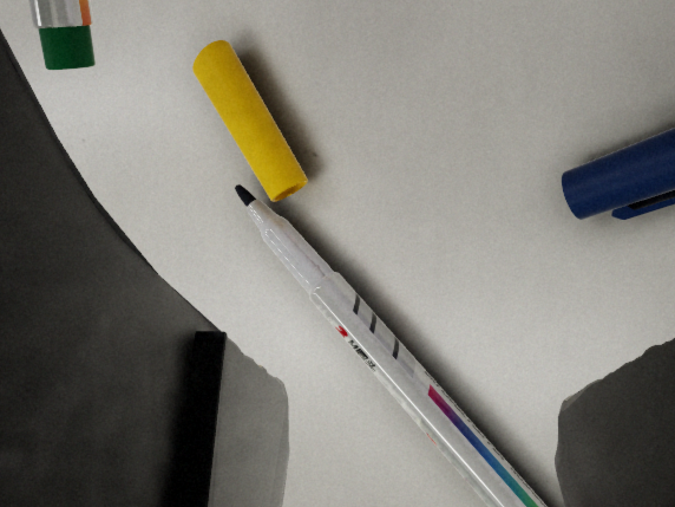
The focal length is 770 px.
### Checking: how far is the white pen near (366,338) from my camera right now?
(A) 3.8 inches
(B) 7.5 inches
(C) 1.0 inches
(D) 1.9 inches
(B)

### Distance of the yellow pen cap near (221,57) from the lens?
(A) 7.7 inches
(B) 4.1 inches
(A)

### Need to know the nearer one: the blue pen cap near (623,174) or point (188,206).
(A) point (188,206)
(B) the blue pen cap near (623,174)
(B)

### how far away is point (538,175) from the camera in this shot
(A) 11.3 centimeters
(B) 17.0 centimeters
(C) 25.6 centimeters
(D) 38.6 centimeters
(B)

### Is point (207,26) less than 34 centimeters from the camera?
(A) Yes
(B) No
(A)

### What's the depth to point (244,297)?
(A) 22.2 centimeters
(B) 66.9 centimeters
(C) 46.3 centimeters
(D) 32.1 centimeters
(A)

